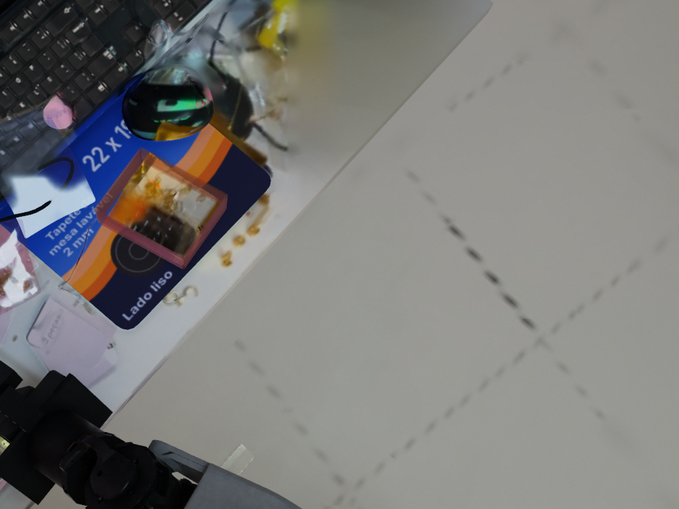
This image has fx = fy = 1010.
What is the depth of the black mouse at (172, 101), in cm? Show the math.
Actual span ≈ 9.5 cm
Opposite edges: (126, 125), (207, 84)
Span in the image = √((207 − 126)² + (125 − 84)²) = 91 px
Distance from the camera = focal length × actual span / span in the image = 1010 × 9.5 / 91 = 105.4 cm
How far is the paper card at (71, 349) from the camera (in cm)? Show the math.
Actual span ≈ 8.5 cm
Opposite edges: (32, 324), (104, 371)
Span in the image = √((104 − 32)² + (371 − 324)²) = 86 px
Distance from the camera = focal length × actual span / span in the image = 1010 × 8.5 / 86 = 99.8 cm
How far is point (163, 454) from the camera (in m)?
0.83
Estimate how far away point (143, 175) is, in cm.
104.1
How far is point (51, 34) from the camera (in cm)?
101.1
